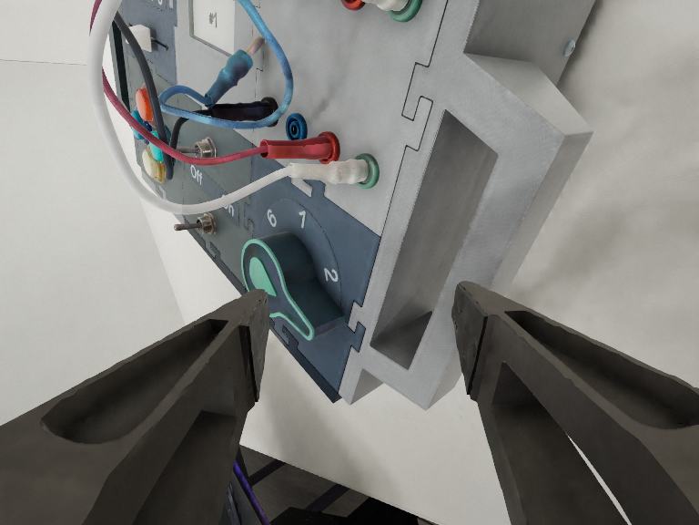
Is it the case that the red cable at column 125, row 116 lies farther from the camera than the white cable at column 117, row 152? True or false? True.
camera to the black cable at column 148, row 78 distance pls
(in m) 0.118 m.
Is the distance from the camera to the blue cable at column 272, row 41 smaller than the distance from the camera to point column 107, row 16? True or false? False.
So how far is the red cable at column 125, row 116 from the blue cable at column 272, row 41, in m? 0.050 m.
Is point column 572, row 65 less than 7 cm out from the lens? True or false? False.
